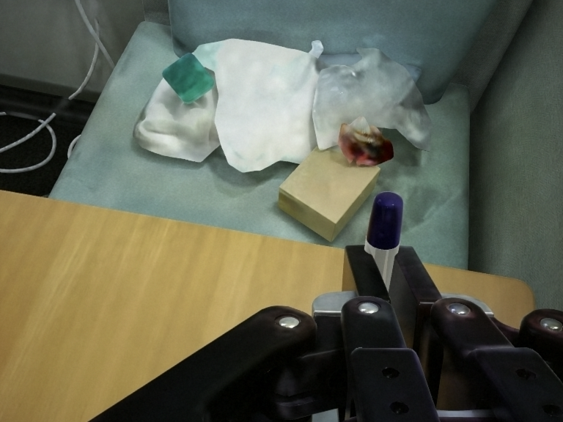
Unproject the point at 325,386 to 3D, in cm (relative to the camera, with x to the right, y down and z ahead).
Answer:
(1.0, 3.8, 12.1)

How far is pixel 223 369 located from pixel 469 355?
46 millimetres

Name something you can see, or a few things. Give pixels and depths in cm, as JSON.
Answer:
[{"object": "clear plastic bag", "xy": [380, 90], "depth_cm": 79.7}, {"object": "white pen", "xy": [386, 239], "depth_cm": 15.5}, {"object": "small carton", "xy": [317, 187], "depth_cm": 77.1}, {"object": "snack pack", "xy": [374, 149], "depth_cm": 77.2}, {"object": "green block", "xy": [183, 73], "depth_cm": 79.6}]

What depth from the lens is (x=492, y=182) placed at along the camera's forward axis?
0.874 metres

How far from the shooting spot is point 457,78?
1.008m

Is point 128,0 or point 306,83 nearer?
point 306,83

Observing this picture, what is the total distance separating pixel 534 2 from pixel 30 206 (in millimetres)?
780

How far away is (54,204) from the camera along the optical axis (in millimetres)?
456

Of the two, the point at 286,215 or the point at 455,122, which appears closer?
the point at 286,215

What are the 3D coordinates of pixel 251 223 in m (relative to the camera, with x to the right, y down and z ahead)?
(-0.044, 0.019, 0.812)

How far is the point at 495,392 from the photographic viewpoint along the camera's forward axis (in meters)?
0.093

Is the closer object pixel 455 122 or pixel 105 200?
pixel 105 200

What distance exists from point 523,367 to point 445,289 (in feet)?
1.103

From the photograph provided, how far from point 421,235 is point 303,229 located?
0.567ft

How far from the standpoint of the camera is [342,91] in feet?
2.542

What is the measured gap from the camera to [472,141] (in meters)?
1.033

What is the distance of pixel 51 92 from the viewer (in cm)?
138.2

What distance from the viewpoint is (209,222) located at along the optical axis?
2.654 ft
